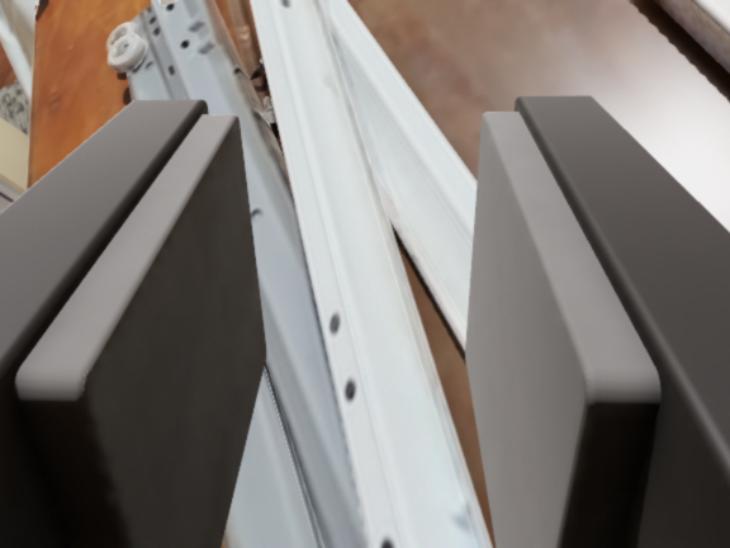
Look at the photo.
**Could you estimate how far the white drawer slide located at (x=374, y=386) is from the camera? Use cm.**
approximately 15.5 cm

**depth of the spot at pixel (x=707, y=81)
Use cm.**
approximately 17.5 cm

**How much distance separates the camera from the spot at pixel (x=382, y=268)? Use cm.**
approximately 17.6 cm

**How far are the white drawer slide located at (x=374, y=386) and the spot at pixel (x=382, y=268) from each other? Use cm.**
approximately 3.4 cm

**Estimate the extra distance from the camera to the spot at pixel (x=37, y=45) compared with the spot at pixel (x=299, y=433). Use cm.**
approximately 19.1 cm

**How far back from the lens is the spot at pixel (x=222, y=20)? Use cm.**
approximately 28.3 cm

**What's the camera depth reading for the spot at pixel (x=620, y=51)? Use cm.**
approximately 19.2 cm

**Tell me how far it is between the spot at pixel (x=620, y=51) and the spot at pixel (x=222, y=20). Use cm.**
approximately 16.6 cm

